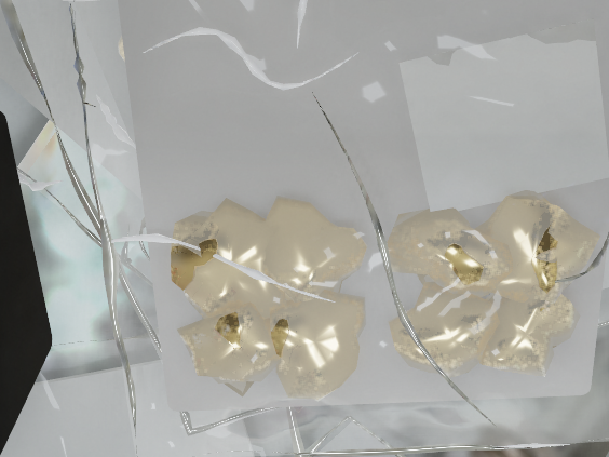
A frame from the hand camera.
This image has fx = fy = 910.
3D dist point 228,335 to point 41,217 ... 24 mm
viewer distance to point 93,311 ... 102 mm
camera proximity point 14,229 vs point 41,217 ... point 14,229
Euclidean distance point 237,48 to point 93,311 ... 36 mm
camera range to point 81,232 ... 98 mm
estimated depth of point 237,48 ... 82 mm
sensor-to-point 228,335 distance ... 94 mm
